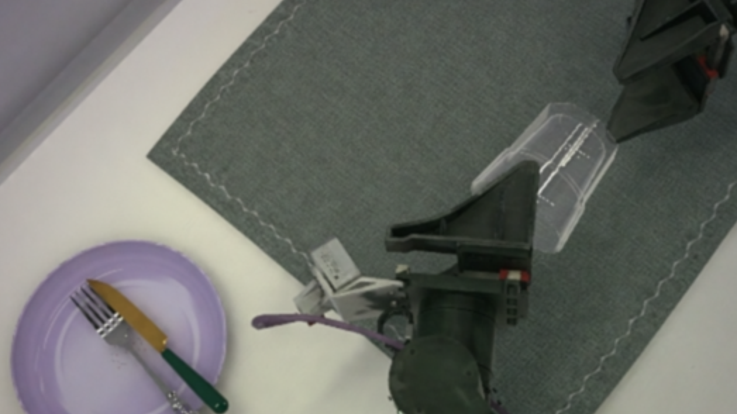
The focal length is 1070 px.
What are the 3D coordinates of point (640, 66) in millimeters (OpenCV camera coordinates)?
(195, -100, 765)

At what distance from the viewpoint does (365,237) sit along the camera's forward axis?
3.275ft

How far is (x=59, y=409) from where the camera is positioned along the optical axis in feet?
3.174

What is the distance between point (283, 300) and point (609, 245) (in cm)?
30.1

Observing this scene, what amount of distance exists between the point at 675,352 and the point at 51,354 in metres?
0.563

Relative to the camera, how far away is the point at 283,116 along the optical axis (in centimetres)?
105.6

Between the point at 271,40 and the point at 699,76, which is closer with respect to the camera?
the point at 699,76

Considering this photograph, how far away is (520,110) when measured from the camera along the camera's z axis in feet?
3.376

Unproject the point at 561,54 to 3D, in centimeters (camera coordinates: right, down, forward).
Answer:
(18.9, -15.0, 104.7)

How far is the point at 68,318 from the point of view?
1.001 metres

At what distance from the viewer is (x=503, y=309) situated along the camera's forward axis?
76.6cm

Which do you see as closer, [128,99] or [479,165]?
[479,165]

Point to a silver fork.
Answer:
(121,328)

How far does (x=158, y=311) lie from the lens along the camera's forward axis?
0.993m

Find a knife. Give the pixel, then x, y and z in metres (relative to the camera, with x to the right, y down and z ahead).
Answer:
[152, 335], at (-0.194, 0.116, 0.964)

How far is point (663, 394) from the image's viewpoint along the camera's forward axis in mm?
916

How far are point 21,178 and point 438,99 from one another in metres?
0.421

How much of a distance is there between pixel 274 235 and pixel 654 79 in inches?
14.72

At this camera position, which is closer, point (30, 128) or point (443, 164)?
point (443, 164)
